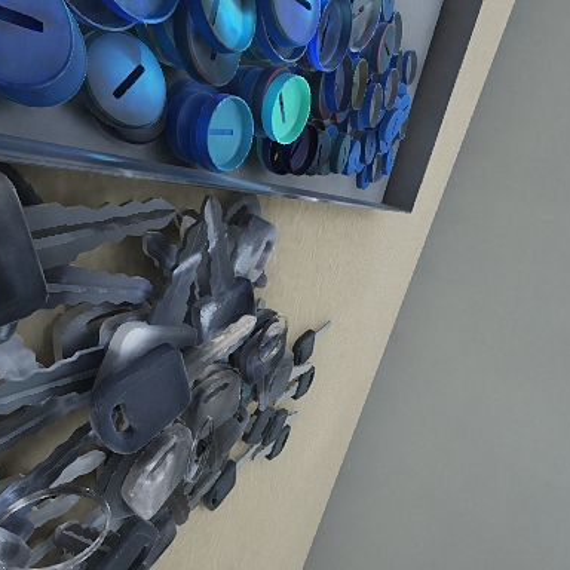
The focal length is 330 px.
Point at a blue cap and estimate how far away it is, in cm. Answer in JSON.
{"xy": [221, 153], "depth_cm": 8.9}
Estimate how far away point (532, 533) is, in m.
0.524
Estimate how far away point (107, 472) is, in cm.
10.6
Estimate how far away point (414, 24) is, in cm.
19.6
